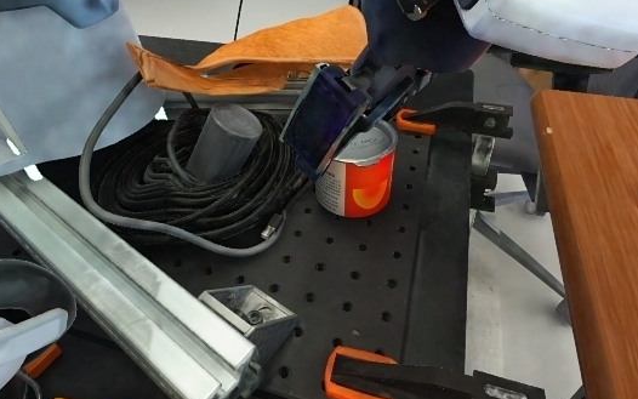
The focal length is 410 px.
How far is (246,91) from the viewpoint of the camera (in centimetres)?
33.7

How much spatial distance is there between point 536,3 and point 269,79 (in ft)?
0.94

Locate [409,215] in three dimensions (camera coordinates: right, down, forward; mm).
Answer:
(70, 10, 334)

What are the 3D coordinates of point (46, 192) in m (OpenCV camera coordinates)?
(-0.201, -0.007, 0.298)

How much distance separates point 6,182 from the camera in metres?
0.32

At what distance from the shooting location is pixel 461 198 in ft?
1.19

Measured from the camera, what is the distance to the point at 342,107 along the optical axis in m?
0.20

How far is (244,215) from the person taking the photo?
30.9 centimetres

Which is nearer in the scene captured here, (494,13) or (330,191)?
(494,13)

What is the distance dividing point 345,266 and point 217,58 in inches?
8.20

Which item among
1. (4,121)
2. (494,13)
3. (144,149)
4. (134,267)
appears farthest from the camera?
(144,149)

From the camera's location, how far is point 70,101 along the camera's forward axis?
0.939 ft

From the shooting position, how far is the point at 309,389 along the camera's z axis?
240 millimetres

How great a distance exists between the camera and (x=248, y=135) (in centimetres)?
31.3

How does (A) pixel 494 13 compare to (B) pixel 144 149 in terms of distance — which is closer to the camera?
(A) pixel 494 13

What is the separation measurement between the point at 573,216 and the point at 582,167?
71mm

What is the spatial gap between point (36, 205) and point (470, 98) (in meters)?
0.44
